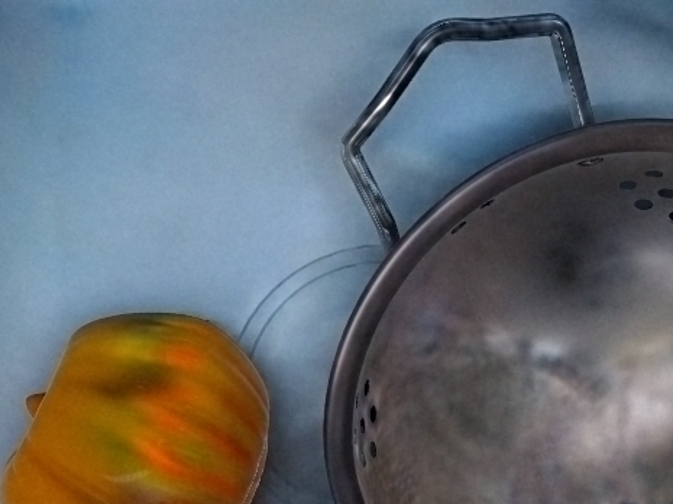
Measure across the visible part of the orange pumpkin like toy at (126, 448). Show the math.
Physical size: about 4.4 cm
Opposite edges: (33, 417), (254, 491)
Apparent size = sqrt((254 - 33)^2 + (491 - 417)^2) = 233 px
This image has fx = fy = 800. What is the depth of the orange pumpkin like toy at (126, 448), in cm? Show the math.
Depth = focal length * physical size / apparent size = 800 * 4.4 / 233 = 15.1 cm
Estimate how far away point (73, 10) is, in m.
0.14
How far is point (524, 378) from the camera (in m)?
0.17
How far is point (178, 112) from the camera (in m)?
0.15
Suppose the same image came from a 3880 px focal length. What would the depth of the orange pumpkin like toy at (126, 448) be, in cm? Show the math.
Depth = focal length * physical size / apparent size = 3880 * 4.4 / 233 = 73.3 cm
